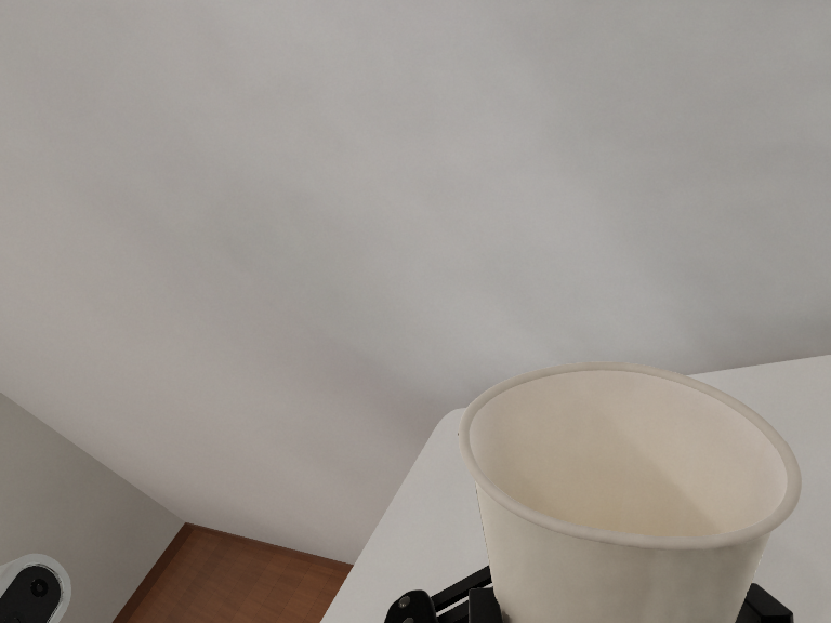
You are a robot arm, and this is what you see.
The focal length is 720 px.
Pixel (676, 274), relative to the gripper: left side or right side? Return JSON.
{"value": "right"}
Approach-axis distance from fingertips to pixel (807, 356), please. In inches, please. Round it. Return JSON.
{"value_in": 13}
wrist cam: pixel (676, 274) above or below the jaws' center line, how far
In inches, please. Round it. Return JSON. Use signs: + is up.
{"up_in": 4}
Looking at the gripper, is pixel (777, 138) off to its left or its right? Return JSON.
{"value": "right"}
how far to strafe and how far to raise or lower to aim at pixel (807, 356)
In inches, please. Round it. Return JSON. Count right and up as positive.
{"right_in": 9, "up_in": 1}
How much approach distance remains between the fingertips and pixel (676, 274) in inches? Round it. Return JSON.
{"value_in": 14}
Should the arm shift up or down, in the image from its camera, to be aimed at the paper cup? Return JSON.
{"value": "up"}
